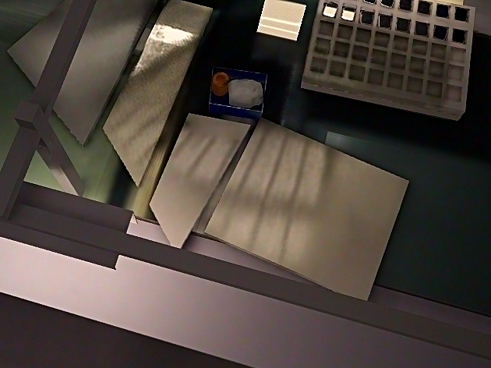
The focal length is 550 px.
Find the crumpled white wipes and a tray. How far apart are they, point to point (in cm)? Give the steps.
Crumpled white wipes: at (250, 90), depth ≈ 160.1 cm
Tray: at (374, 74), depth ≈ 162.4 cm
Offset across the image ≈ 36.9 cm
Depth offset = 162.4 − 160.1 = 2.3 cm
Distance = √(offset across the image² + depth offset²) = √(36.9² + 2.3²) = 37.0 cm
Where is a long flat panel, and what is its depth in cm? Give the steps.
Position in the image: (148, 105)
Edges: (128, 78), (176, 98)
Size in the image = √((176 − 128)² + (98 − 78)²) = 52 px
Real size ≈ 16.0 cm
Depth = focal length × real size ÷ size in the image = 550 × 16.0 ÷ 52 = 169.2 cm
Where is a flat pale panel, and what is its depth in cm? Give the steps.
Position in the image: (176, 204)
Edges: (159, 225), (220, 119)
Size in the image = √((220 − 159)² + (225 − 119)²) = 122 px
Real size ≈ 36.0 cm
Depth = focal length × real size ÷ size in the image = 550 × 36.0 ÷ 122 = 162.3 cm
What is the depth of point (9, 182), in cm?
108.9
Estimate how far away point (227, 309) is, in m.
1.48
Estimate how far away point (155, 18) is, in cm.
175.9
